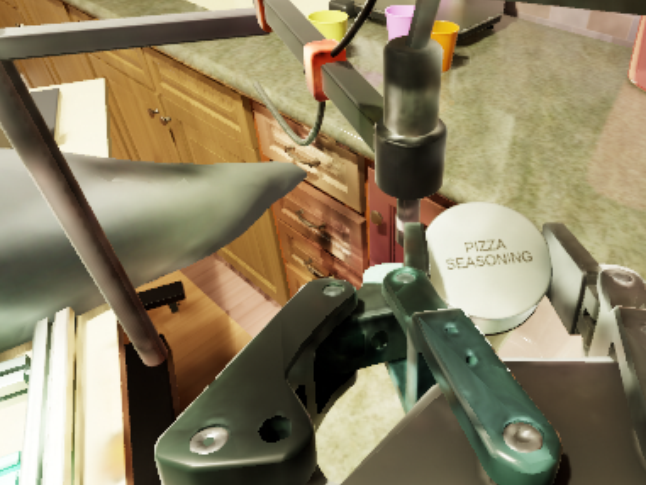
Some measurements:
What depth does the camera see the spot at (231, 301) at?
180.4 centimeters
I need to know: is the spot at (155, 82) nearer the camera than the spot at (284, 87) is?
no
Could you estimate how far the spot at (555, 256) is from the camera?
14.2 centimeters
